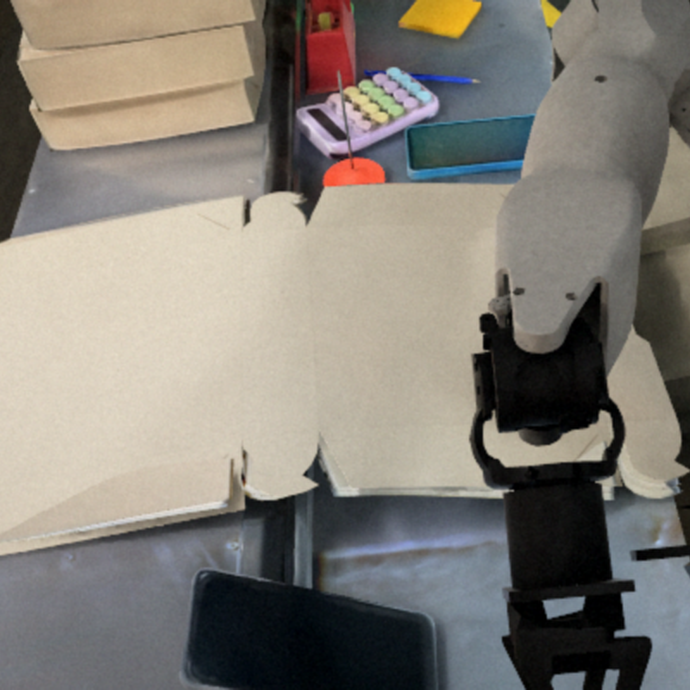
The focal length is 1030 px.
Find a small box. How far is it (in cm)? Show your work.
Pixel: (197, 68)
Opposite edges: (20, 71), (253, 62)
Size in pixels = sqrt((253 - 20)^2 + (71 - 62)^2) = 233 px
True size ≈ 22.8 cm
Distance from the camera = focal length * true size / size in pixels = 1030 * 22.8 / 233 = 100.8 cm
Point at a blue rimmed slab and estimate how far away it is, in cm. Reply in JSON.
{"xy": [506, 137], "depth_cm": 113.2}
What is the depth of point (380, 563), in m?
0.803
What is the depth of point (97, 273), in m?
0.958
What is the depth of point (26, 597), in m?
0.752
